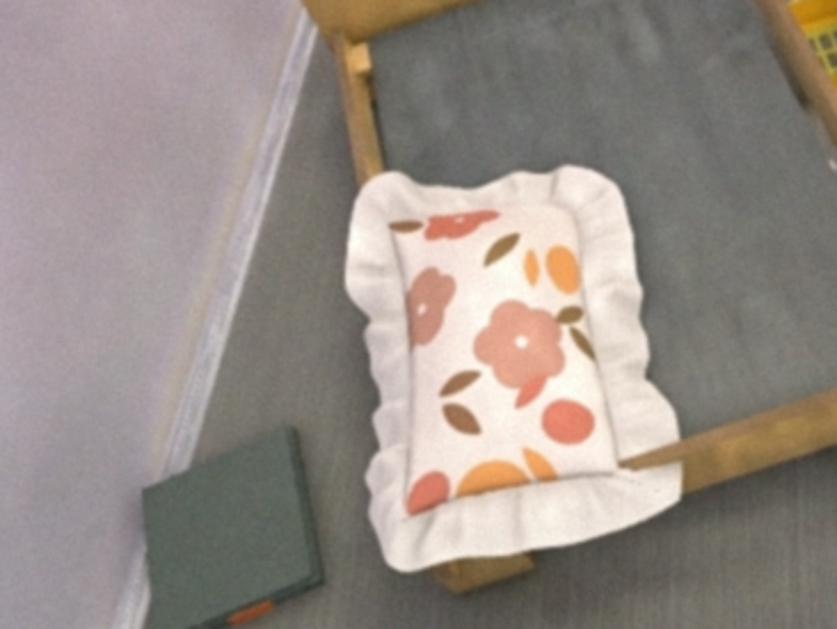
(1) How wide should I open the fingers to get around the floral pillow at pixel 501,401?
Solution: about 7.5 in
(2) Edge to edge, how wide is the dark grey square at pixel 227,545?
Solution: about 5.1 in
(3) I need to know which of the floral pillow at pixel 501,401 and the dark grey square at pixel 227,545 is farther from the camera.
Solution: the dark grey square
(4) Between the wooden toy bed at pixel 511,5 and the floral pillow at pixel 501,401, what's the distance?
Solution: about 16.2 in
